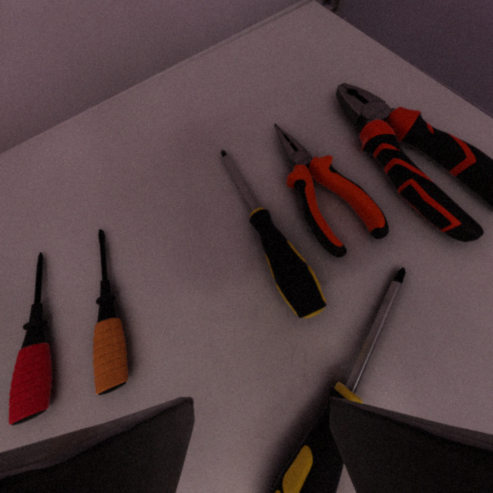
What's the sideways correction so the jaws line up with the red ribbed handle located at 26,387?
7.4 inches to the left
Give the two-axis move, ignoring depth, that centers the gripper on the orange long nose pliers located at 309,166.
2.2 inches to the right and 4.8 inches up
The spot at 79,277, relative to the gripper: left side or right side?
Left
Hey, is the spot at 323,372 within 2 inches of your fingertips right now? (yes/no)
No
